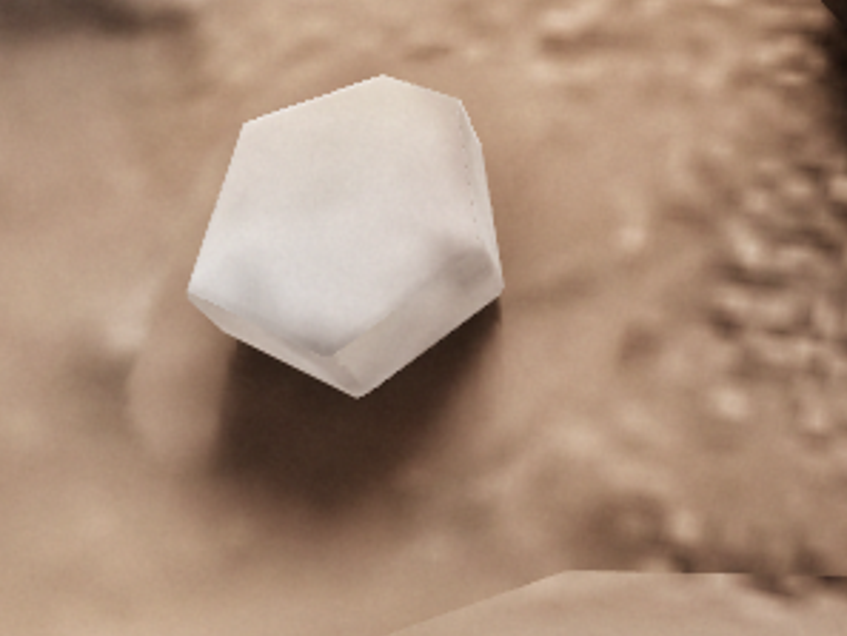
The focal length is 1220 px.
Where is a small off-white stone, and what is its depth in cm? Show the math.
Location: (375, 275)
Edges: (314, 376), (414, 86)
Size in the image = √((414 - 314)² + (376 - 86)²) = 307 px
Physical size ≈ 4.4 cm
Depth = focal length × physical size / size in the image = 1220 × 4.4 / 307 = 17.5 cm
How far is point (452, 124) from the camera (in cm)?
17.4
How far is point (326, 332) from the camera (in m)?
0.162
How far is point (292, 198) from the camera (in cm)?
16.9
